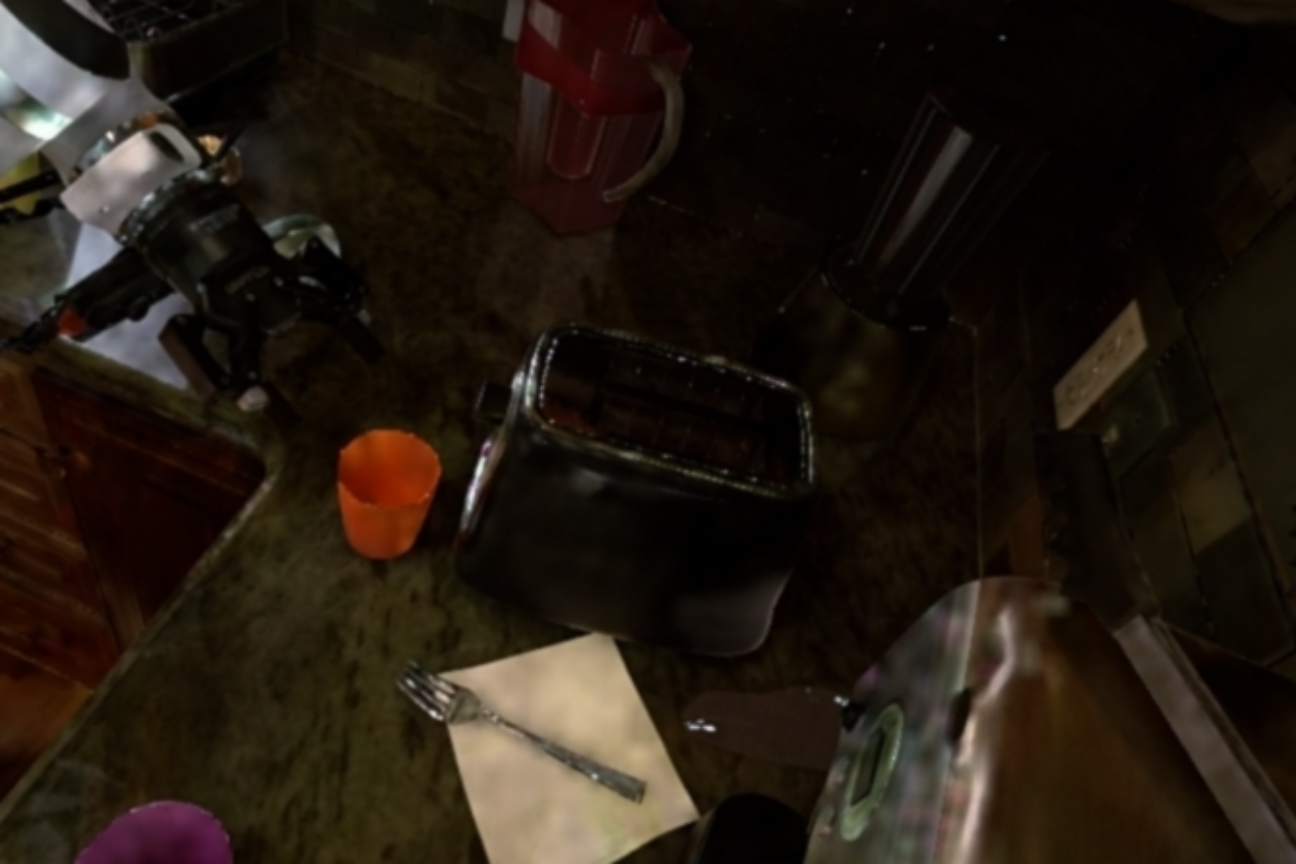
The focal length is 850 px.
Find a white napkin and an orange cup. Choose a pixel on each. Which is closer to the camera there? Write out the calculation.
White napkin: pixel (566, 835), depth ≈ 57.0 cm
Orange cup: pixel (374, 481), depth ≈ 69.9 cm
Compare the depths: 57.0 < 69.9
Closer to the camera: white napkin
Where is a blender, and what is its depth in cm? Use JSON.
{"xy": [857, 338], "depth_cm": 85.6}
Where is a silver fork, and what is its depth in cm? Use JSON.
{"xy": [463, 713], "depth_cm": 60.6}
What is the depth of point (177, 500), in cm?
83.9
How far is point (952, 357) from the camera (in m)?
1.085
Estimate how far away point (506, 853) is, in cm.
55.4
